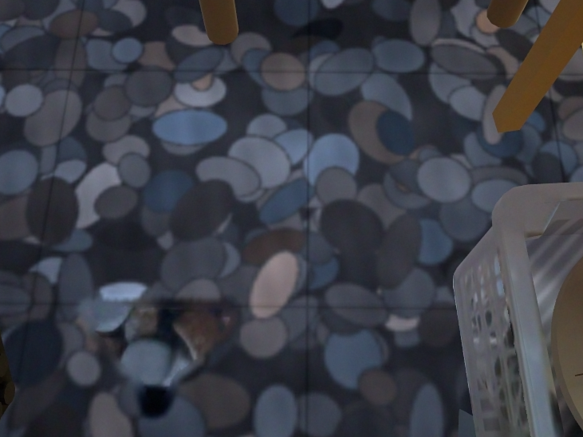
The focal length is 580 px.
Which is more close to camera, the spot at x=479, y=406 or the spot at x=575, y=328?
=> The spot at x=575, y=328
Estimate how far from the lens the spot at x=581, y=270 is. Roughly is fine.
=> 0.44 metres
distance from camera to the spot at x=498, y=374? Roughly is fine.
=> 0.45 metres
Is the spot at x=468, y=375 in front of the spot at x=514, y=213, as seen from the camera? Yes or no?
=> No
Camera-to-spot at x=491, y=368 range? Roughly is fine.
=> 0.46 metres
